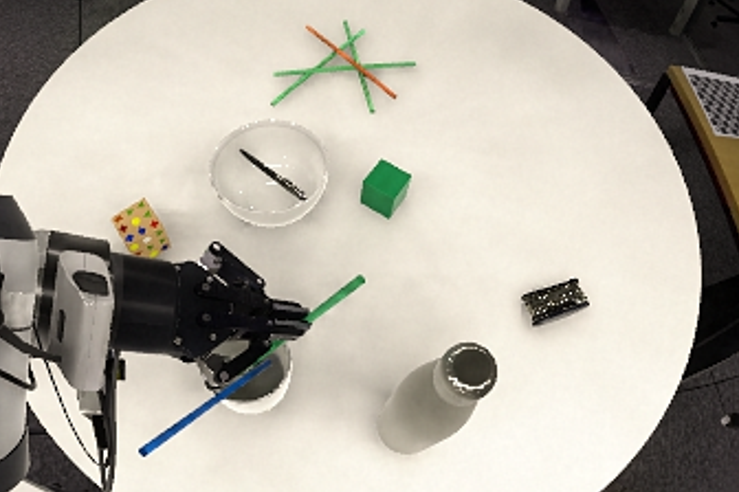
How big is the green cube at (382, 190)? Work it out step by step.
Actual size ≈ 6.9 cm
Endpoints: (371, 210), (397, 167)
Size in pixels = √((397 - 371)² + (210 - 167)²) = 50 px
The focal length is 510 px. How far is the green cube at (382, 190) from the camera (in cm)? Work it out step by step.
Distance from the camera = focal length × actual size / size in pixels = 510 × 6.9 / 50 = 70.4 cm
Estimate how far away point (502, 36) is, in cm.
93.3
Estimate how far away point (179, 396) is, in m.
0.550
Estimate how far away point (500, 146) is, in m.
0.768
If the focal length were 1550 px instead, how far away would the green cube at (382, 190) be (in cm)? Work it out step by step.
Distance from the camera = focal length × actual size / size in pixels = 1550 × 6.9 / 50 = 213.9 cm
